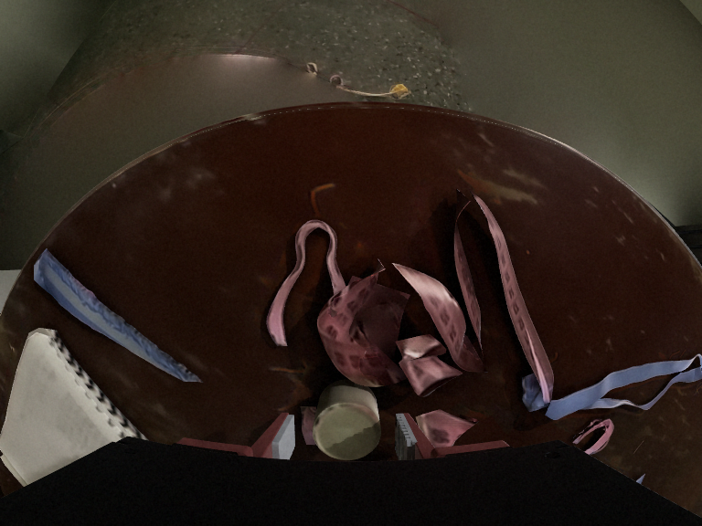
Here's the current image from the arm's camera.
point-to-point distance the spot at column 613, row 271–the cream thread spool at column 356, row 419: 8.1 inches
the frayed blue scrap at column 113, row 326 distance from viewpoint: 8.2 inches
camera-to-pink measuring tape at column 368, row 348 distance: 8.0 inches
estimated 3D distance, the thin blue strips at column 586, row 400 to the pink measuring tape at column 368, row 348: 6.5 inches
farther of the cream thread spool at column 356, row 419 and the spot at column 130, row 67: The spot at column 130, row 67
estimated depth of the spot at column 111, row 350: 8.3 inches
